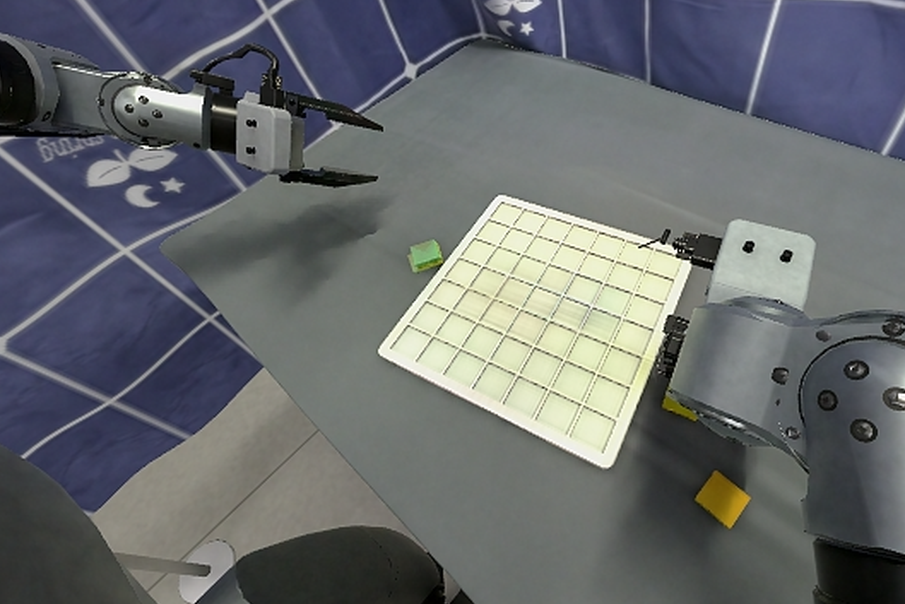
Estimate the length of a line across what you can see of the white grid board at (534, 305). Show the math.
True size ≈ 22.6 cm
Opposite edges: (446, 261), (653, 365)
Size in the image = sqrt((653 - 446)^2 + (365 - 261)^2) = 232 px
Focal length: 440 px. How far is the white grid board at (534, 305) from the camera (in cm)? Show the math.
Distance from the camera = focal length * true size / size in the image = 440 * 22.6 / 232 = 42.9 cm
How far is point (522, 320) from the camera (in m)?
0.414
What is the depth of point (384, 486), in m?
0.340
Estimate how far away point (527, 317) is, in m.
0.415
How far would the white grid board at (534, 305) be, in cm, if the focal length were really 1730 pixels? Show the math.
Distance from the camera = focal length * true size / size in the image = 1730 * 22.6 / 232 = 168.5 cm
